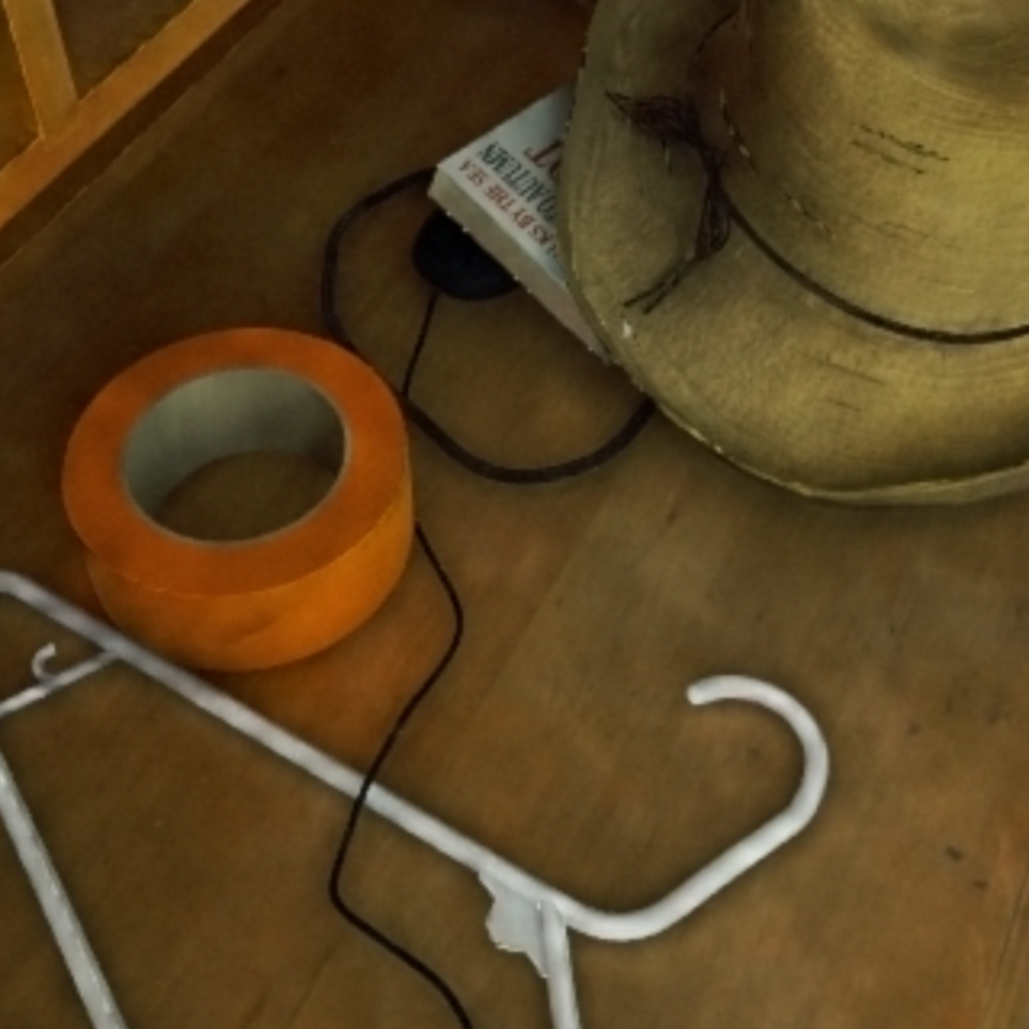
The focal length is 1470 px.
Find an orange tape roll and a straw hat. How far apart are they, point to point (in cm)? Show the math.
Orange tape roll: pixel (191, 406), depth ≈ 54.5 cm
Straw hat: pixel (924, 117), depth ≈ 50.1 cm
Difference in the image plane ≈ 27.7 cm
Depth difference = 54.5 − 50.1 = 4.4 cm
Total distance = √(difference in the image plane² + depth difference²) = √(27.7² + 4.4²) = 28.0 cm
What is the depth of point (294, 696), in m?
0.50
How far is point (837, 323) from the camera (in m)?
0.55
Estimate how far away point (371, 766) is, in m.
0.47
